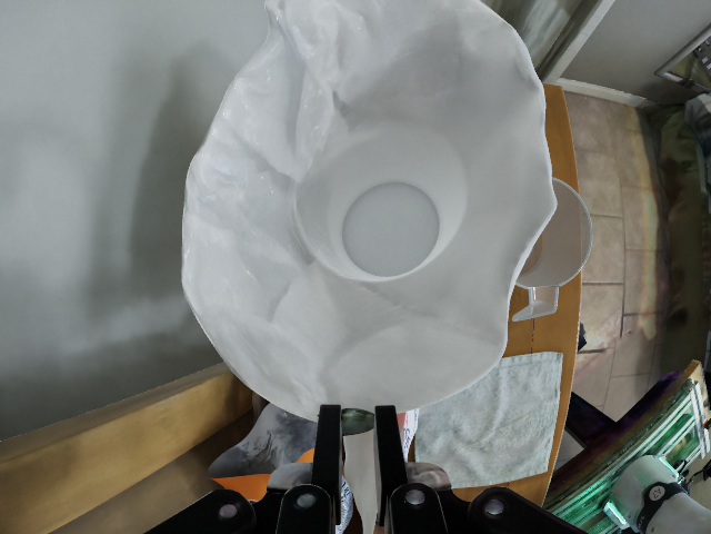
<question>Checking: how far is the white trash container at <430, 223> from my camera right now?
A: 67.6 centimetres
B: 105.8 centimetres
C: 43.2 centimetres</question>
<answer>C: 43.2 centimetres</answer>
<question>Give the depth of the surface at <509, 243> relative to the camera.
A: 9.4 centimetres
B: 14.2 centimetres</question>
<answer>B: 14.2 centimetres</answer>
<question>How far into the scene is the surface at <542, 443>, counting from the camera?
A: 136.4 centimetres
B: 75.1 centimetres
C: 41.4 centimetres
D: 247.5 centimetres</question>
<answer>C: 41.4 centimetres</answer>
